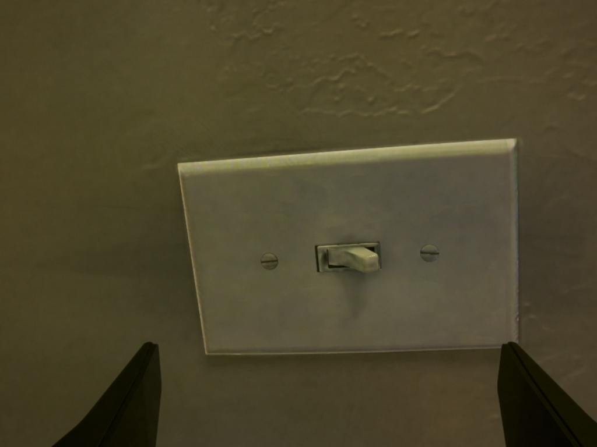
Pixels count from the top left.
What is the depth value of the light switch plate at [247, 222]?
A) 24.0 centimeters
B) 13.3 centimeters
A) 24.0 centimeters
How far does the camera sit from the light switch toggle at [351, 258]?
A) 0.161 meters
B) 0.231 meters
B) 0.231 meters
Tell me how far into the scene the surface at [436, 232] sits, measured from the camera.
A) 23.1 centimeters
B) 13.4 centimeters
A) 23.1 centimeters
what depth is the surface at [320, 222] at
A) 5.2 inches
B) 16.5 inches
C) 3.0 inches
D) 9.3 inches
D) 9.3 inches
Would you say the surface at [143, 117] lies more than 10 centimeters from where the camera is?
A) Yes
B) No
A) Yes
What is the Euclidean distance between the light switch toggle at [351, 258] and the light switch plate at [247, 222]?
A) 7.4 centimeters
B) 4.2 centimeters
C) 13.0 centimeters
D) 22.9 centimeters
B) 4.2 centimeters
